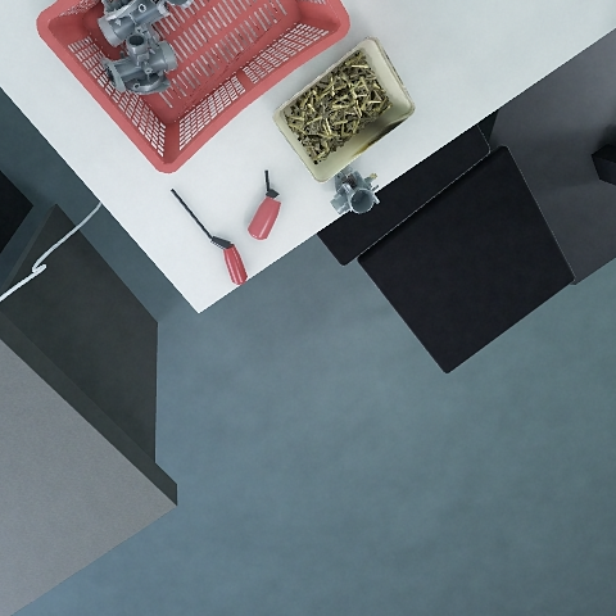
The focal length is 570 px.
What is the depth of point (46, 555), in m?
1.053
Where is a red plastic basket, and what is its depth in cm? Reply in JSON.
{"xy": [72, 28], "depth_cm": 67.5}
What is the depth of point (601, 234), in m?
1.619
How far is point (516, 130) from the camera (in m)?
1.420
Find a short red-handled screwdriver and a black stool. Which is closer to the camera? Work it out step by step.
Short red-handled screwdriver: pixel (266, 207), depth: about 82.6 cm
Black stool: pixel (471, 244), depth: about 135.0 cm
Depths: 82.6 < 135.0
Answer: short red-handled screwdriver
